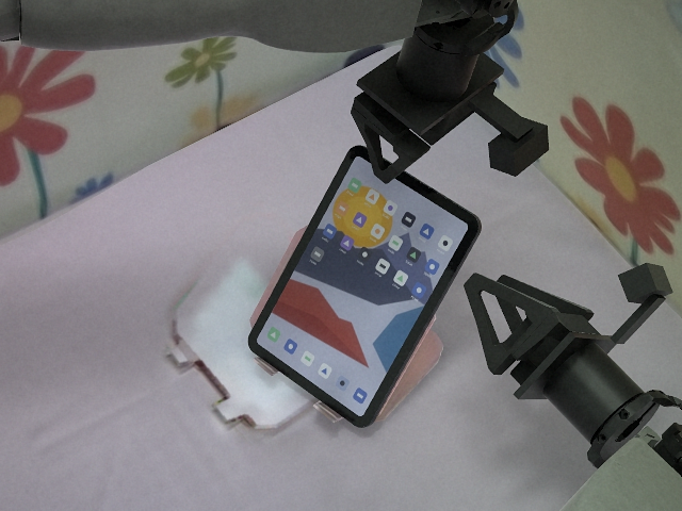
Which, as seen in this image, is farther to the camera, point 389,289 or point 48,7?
point 389,289

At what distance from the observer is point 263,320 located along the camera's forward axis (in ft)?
4.571

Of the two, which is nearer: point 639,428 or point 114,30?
point 114,30

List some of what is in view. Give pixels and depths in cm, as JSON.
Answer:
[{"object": "small tablet", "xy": [357, 302], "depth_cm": 135.3}, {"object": "pink tablet stand", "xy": [417, 369], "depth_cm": 139.3}]

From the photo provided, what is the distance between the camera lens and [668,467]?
3.762 feet

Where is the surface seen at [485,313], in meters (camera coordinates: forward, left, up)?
(1.252, -0.112, -0.045)

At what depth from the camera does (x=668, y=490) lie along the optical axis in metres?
1.118

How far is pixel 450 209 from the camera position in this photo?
131.9 centimetres

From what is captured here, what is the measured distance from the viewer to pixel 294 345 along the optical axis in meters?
1.378

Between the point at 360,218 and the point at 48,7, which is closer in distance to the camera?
the point at 48,7

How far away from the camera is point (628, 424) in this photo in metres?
1.207

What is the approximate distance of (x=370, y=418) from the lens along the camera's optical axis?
1.341 meters

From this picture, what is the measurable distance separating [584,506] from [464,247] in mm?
304

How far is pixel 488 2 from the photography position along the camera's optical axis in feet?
3.716

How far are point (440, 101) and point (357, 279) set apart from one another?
0.198 meters

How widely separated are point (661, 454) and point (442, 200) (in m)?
0.279

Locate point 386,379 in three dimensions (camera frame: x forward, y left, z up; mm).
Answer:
(1336, -37, -103)

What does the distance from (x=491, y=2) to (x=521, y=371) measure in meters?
0.290
